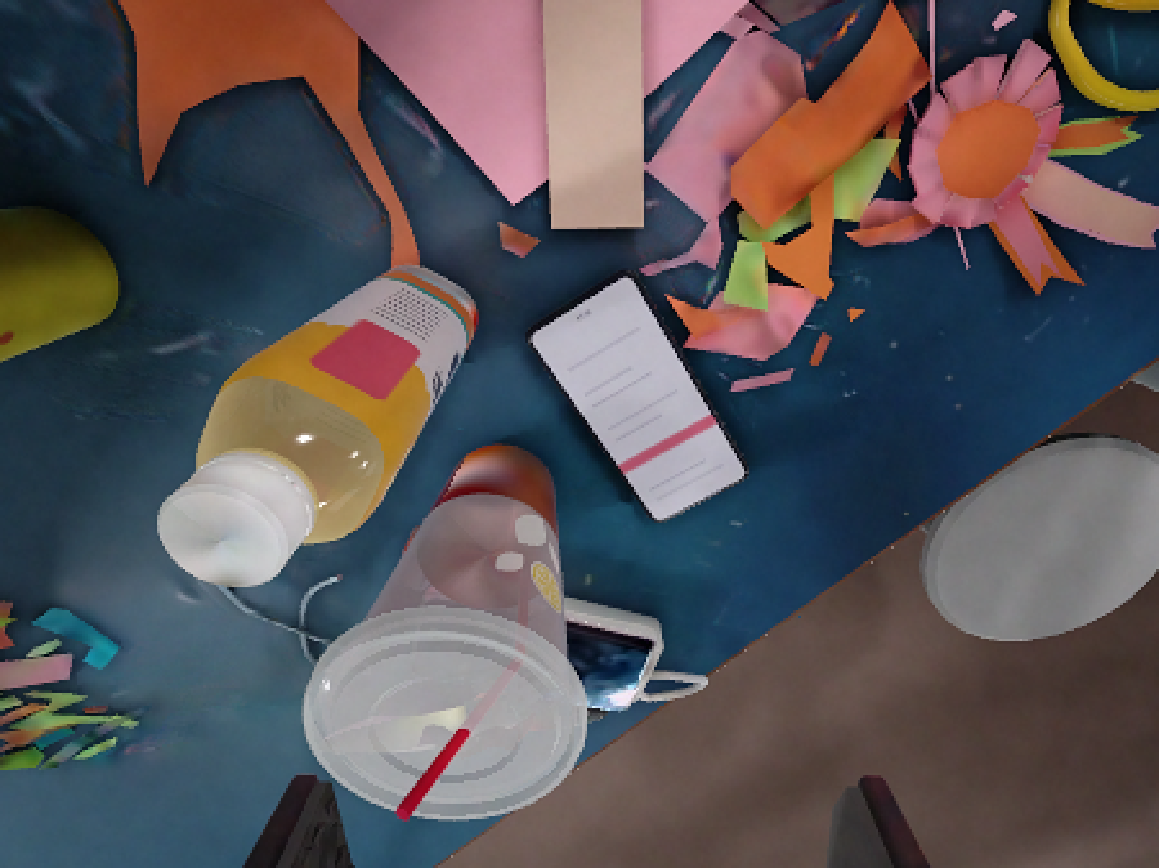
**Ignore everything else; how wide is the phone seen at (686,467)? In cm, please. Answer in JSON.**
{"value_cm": 7.3}

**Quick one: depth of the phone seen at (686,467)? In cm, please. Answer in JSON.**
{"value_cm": 38.3}

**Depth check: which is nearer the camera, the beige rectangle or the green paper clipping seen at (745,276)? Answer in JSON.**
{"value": "beige rectangle"}

